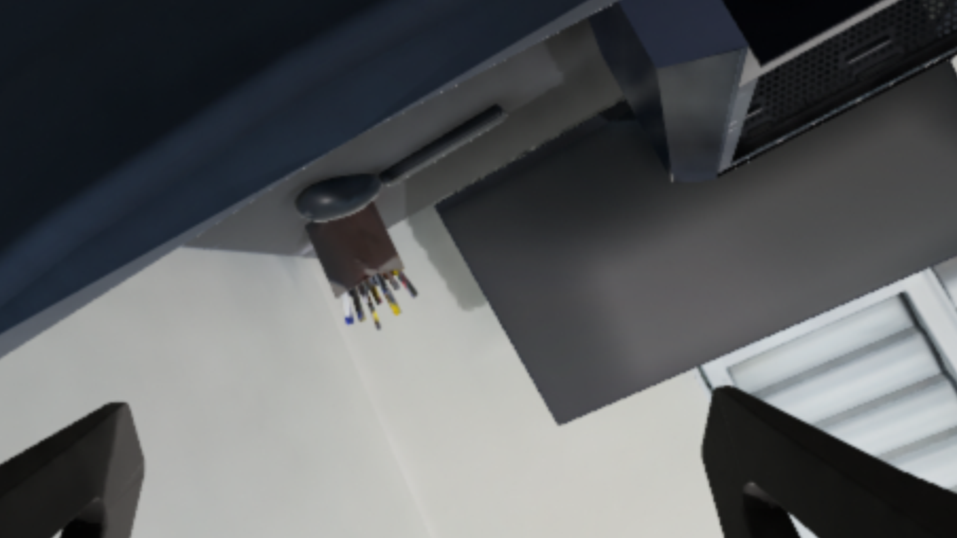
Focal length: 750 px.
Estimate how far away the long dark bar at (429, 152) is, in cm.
89.9
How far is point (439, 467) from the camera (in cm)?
115.2
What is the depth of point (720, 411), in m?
0.11
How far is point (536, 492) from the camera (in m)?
1.10
